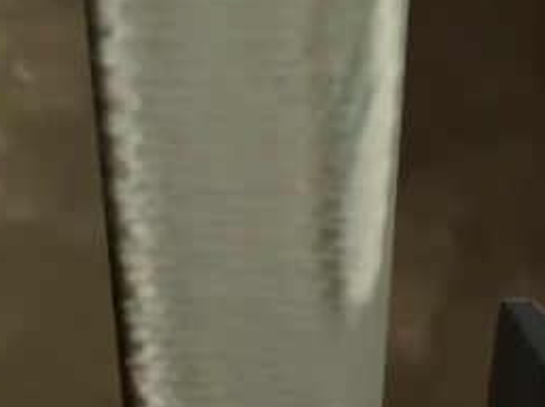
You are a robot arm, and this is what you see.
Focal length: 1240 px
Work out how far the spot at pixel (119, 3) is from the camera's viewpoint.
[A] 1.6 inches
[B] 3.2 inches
[B]
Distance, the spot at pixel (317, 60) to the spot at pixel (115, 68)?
0.5 inches.
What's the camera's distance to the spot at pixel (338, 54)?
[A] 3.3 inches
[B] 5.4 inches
[A]
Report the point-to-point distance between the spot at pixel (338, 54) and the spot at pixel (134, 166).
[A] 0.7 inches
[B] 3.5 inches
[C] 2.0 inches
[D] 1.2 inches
[A]
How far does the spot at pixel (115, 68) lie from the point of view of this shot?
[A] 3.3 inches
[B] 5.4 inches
[A]
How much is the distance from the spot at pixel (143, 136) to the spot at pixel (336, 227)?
0.6 inches.
